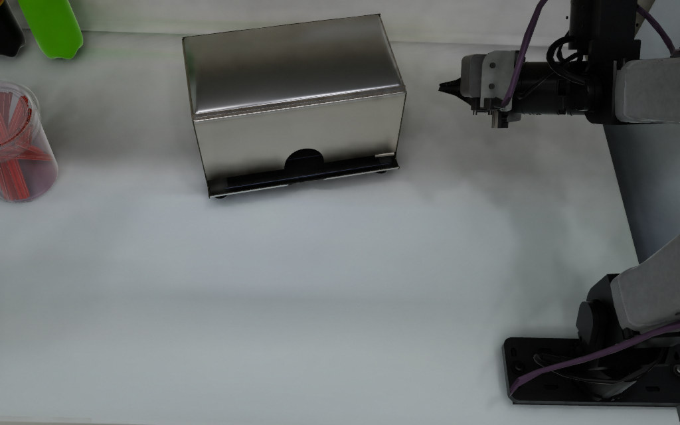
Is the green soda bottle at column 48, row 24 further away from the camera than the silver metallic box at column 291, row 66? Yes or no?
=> yes
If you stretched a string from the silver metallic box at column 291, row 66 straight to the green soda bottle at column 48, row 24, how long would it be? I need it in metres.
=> 0.375
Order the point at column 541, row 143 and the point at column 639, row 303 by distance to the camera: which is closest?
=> point at column 639, row 303
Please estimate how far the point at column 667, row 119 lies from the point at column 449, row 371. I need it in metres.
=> 0.353
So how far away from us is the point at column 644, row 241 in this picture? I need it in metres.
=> 0.922
